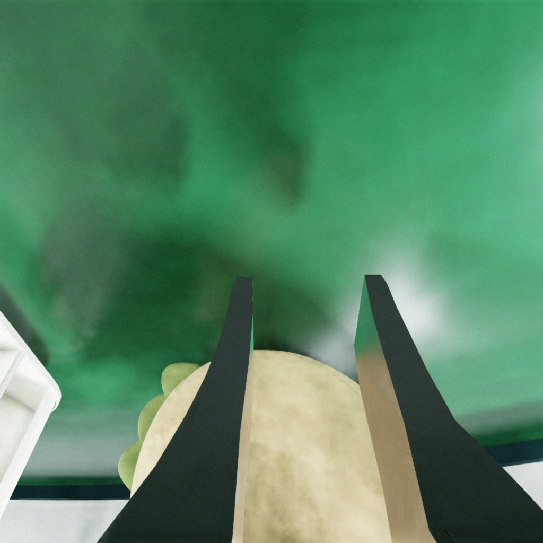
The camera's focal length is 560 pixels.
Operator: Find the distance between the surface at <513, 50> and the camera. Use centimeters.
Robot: ~10 centimeters
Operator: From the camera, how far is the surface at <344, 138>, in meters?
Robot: ~0.11 meters
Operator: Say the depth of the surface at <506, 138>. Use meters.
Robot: ~0.11 meters
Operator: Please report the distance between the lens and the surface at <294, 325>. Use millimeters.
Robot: ~161 millimeters
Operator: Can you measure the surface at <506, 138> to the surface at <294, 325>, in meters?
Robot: ~0.08 meters
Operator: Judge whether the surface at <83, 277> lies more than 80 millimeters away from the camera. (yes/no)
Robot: yes
